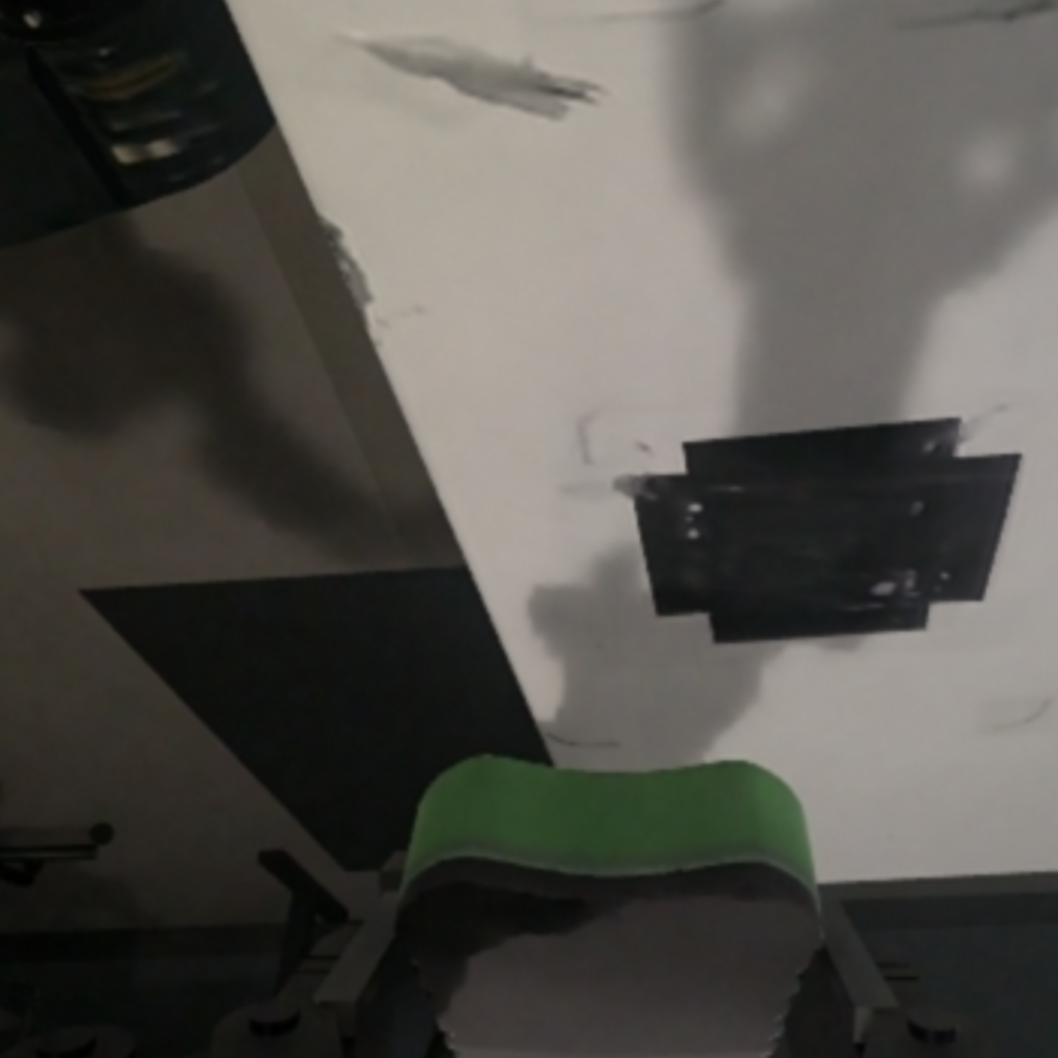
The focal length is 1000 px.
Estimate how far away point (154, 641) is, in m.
1.900
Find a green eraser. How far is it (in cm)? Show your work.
Pixel: (584, 891)
Opposite edges: (394, 929), (823, 939)
Span in the image = √((823 - 394)² + (939 - 929)²) = 429 px
Physical span ≈ 5.3 cm
Distance = focal length × physical span / span in the image = 1000 × 5.3 / 429 = 12.4 cm
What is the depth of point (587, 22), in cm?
25.6
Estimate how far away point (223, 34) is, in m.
0.490
